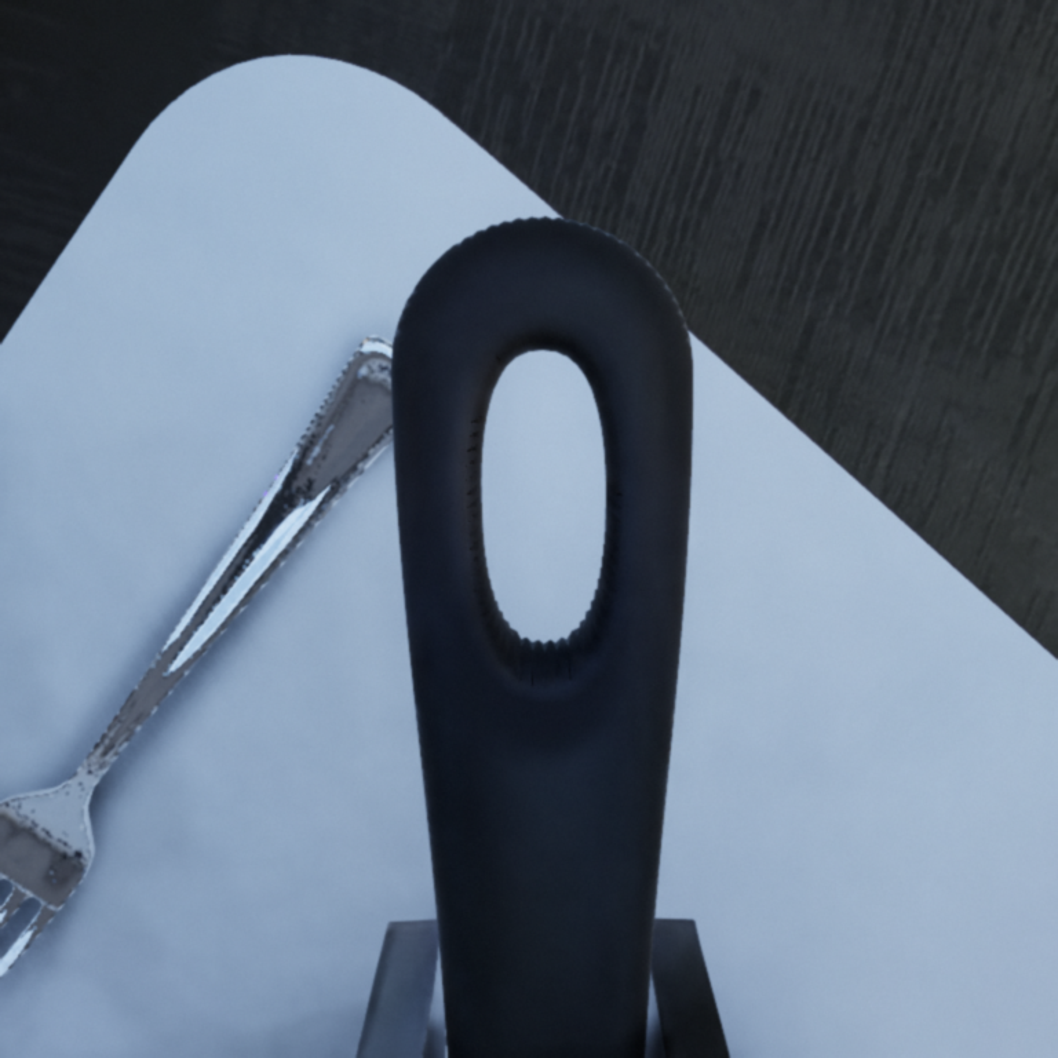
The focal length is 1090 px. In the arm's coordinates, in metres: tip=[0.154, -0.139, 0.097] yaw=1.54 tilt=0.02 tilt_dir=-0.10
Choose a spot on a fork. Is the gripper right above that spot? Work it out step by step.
Fork: at (320, 473)
Going straight down, the gripper lands at: (536, 697)
Error right in the picture ≈ -0.044 m
Error up in the picture ≈ 0.050 m
Picture right, in the arm's axes = (cos(yaw), sin(yaw)) = (cos(1.54), sin(1.54)) = (0.031, 1.000)
Picture up, in the arm's axes = (-sin(yaw), cos(yaw)) = (-1.000, 0.031)
Move = error right × picture right + error up × picture up = -0.044 × (0.031, 1.000) + 0.050 × (-1.000, 0.031) = (-0.051, -0.042) m
Target = tip + move = (0.154, -0.139) + (-0.051, -0.042) = (0.103, -0.181) m
Distance to move = √((-0.051)² + (-0.042)²) = 0.066 m
Lined up (within 0.02 m)? 0.066 ≥ 0.02, so no
